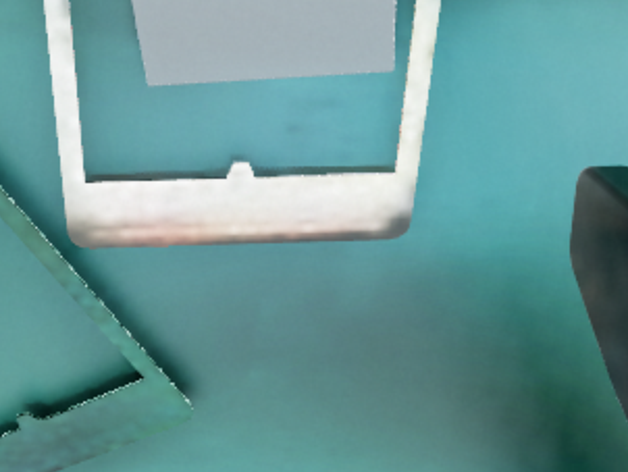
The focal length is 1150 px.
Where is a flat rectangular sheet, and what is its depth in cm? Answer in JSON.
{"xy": [196, 30], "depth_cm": 14.5}
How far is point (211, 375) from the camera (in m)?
0.19
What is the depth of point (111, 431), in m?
0.19
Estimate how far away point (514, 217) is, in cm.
16.9
